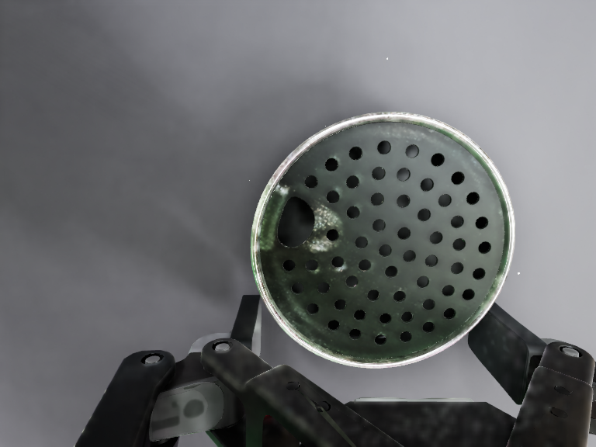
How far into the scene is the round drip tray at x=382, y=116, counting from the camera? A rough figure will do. 12 cm
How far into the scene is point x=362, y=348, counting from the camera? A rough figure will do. 14 cm
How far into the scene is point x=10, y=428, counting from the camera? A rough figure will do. 18 cm
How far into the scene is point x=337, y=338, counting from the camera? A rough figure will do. 14 cm
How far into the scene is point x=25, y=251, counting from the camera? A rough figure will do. 16 cm
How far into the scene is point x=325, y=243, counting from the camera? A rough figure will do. 13 cm
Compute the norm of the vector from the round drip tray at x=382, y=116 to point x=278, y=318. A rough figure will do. 8 cm
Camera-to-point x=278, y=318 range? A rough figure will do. 13 cm
